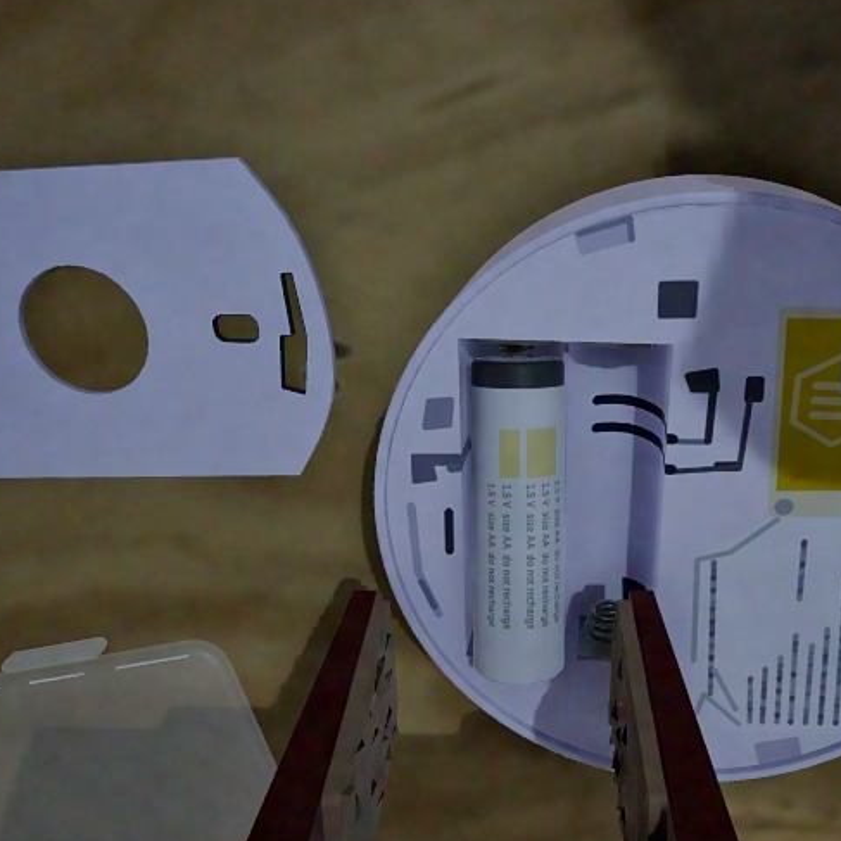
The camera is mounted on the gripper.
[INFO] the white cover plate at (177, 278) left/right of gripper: Left.
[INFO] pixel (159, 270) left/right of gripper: Left.
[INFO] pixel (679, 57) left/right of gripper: Right.
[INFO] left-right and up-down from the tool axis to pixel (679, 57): Right by 28 mm, then up by 83 mm.
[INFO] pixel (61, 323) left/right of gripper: Left.
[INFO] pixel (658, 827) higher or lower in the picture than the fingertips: Lower.
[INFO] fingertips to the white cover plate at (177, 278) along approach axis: 52 mm.
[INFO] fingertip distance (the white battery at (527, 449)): 32 mm.
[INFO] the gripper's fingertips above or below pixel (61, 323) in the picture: Below.
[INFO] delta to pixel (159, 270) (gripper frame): Left by 64 mm, then up by 47 mm, then forward by 52 mm.
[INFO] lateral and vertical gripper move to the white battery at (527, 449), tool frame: Right by 4 mm, then up by 32 mm.
